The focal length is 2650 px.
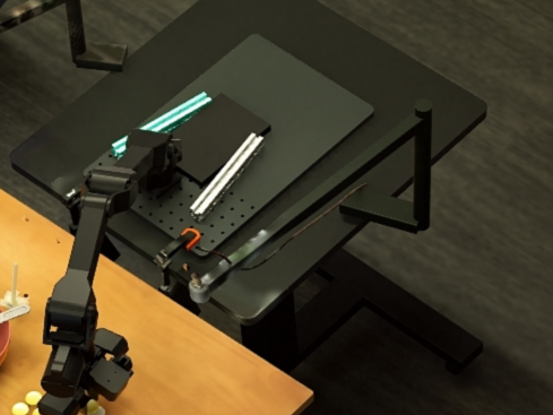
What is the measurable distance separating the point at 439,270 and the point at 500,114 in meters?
0.472

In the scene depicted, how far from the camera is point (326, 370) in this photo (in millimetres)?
5408

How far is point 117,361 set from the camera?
14.117ft

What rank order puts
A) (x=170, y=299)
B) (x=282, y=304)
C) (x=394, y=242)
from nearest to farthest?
(x=170, y=299), (x=282, y=304), (x=394, y=242)

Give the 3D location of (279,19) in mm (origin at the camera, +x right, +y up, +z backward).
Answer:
(6, 352, -4984)

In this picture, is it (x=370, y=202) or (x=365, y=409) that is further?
(x=365, y=409)

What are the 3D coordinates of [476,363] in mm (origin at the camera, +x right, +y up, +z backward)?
(408, -318, -5408)

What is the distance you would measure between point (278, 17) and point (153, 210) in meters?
0.526

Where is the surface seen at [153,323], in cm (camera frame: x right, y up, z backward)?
(-21.1, -19.9, -453.7)

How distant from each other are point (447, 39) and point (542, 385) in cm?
100.4

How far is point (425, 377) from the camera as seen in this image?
538.9cm

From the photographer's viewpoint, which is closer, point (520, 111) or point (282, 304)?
point (282, 304)

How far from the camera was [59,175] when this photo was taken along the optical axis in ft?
15.634

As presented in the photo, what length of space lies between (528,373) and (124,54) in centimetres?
110.8

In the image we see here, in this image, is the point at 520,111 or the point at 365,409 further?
the point at 520,111

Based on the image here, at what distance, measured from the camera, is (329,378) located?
5.395 metres

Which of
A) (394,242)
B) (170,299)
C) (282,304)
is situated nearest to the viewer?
(170,299)

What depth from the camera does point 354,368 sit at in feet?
17.749

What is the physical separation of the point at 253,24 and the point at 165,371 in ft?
2.682

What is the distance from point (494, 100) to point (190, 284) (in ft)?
6.075

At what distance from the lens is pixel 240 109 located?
189.15 inches

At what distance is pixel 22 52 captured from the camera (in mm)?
6039

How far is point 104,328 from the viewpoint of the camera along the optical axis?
4392mm
